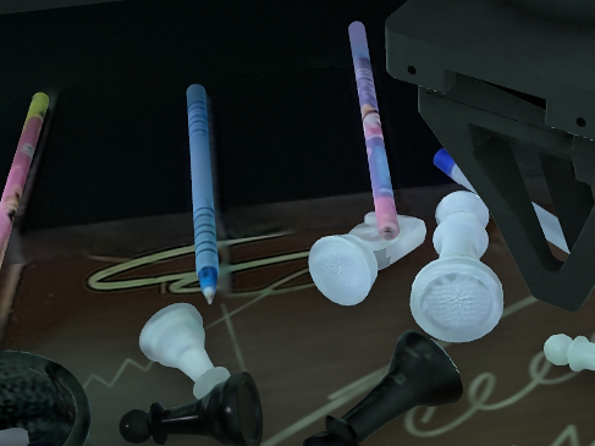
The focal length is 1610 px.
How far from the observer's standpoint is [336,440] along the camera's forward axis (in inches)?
17.86

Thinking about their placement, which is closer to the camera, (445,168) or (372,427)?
(372,427)

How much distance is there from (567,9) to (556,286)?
0.10 meters

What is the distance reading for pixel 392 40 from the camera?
387 millimetres

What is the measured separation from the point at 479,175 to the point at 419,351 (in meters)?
0.06

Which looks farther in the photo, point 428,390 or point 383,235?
point 383,235

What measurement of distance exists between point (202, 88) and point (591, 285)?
215 millimetres

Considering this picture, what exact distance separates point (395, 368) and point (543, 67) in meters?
0.13

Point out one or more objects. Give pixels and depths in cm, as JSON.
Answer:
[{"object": "white pawn", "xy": [574, 354], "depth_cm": 47.7}, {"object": "patterned pencil", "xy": [386, 209], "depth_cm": 52.9}, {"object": "blue pen", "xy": [198, 146], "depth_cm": 57.3}]

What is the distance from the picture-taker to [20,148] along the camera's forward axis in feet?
1.92

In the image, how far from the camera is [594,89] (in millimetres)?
361

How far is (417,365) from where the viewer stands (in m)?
0.46

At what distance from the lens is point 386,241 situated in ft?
1.73

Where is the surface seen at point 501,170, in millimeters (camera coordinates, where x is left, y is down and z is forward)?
(-55, -14, 432)

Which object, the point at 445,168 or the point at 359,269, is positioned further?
the point at 445,168

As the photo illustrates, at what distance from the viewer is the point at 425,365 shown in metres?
0.46

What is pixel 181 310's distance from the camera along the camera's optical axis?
1.624ft

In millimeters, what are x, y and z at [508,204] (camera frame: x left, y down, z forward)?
(-57, -5, 435)
